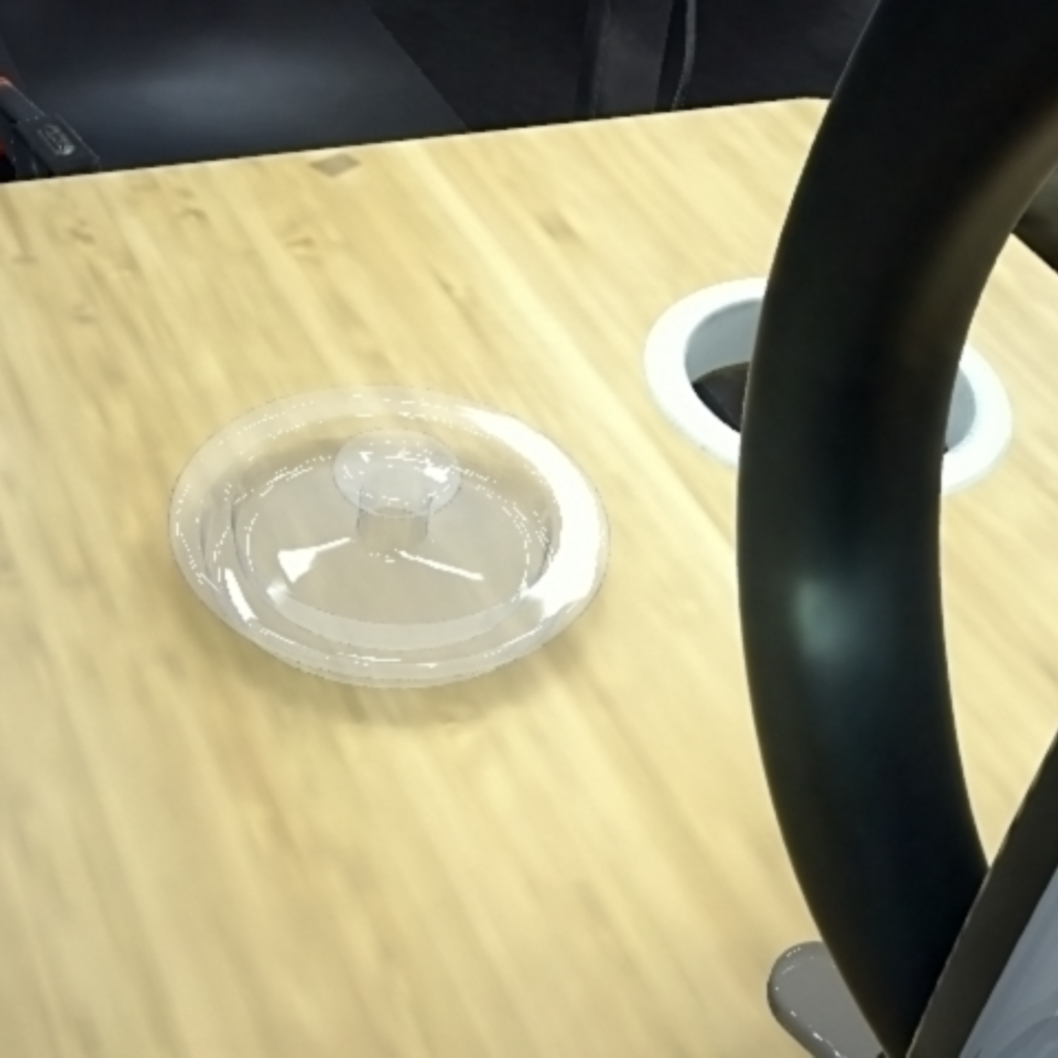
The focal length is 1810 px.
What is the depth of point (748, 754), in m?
0.360
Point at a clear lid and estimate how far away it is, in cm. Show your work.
Pixel: (336, 494)
Edges: (167, 521), (610, 552)
Apparent span = √((610 − 167)² + (552 − 521)²) = 444 px
Physical span ≈ 9.0 cm
Distance = focal length × physical span ÷ apparent span = 1810 × 9.0 ÷ 444 = 36.7 cm
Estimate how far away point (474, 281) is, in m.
0.478
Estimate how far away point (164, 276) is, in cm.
46.0
